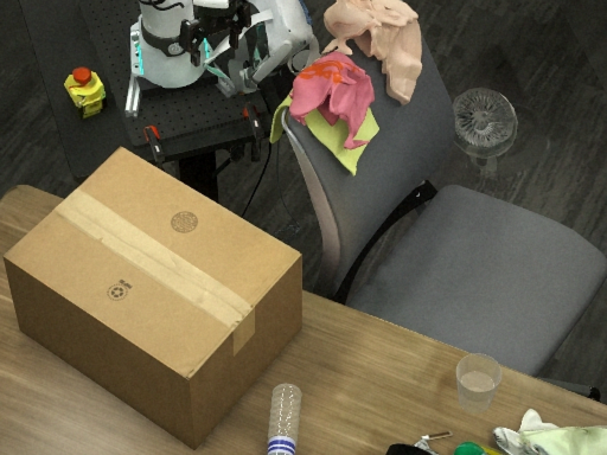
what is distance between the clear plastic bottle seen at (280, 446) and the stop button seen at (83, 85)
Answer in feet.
3.1 ft.
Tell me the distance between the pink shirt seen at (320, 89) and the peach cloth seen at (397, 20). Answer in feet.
0.9 ft.
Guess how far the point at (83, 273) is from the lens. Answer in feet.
10.7 ft.
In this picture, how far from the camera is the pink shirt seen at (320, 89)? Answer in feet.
11.0 ft.
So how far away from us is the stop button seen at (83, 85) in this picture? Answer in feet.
12.1 ft.
